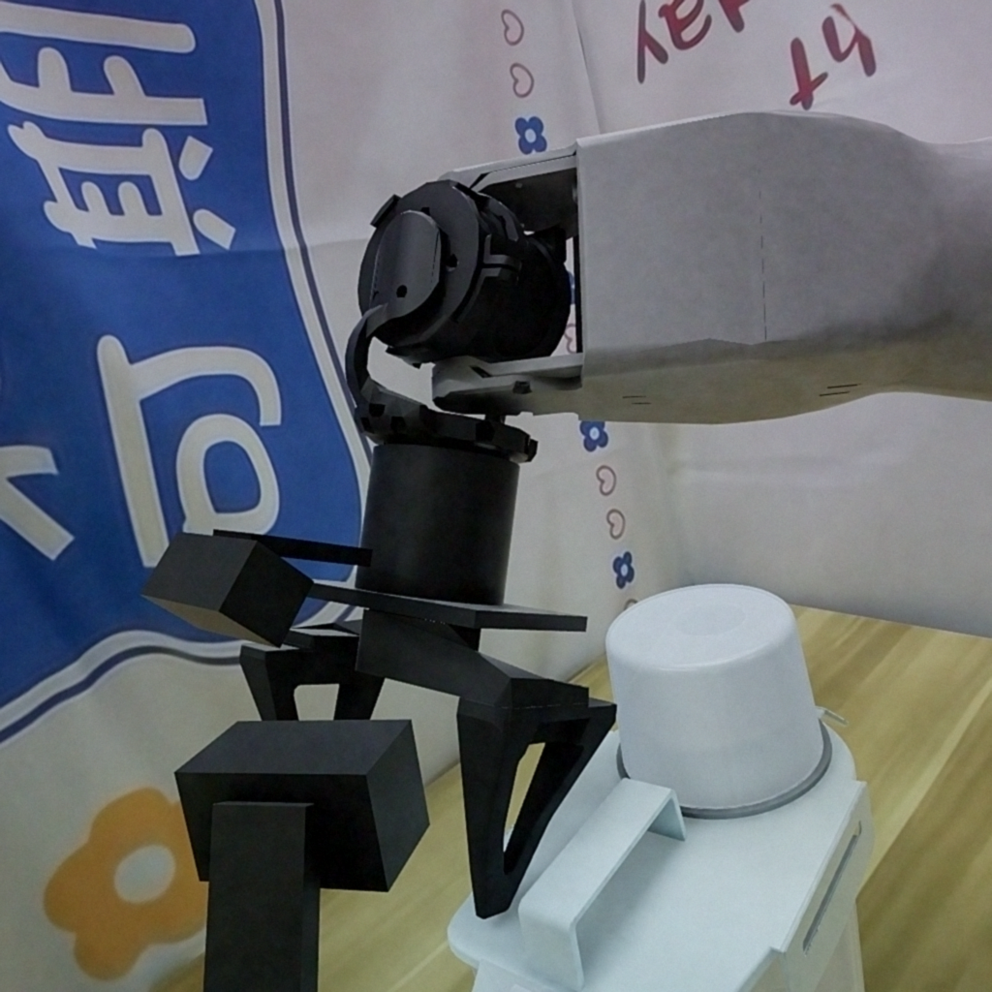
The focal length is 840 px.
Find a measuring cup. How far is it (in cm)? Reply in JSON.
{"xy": [748, 709], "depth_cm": 29.6}
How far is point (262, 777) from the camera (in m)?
0.159
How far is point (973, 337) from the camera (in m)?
0.283
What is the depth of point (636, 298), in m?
0.283
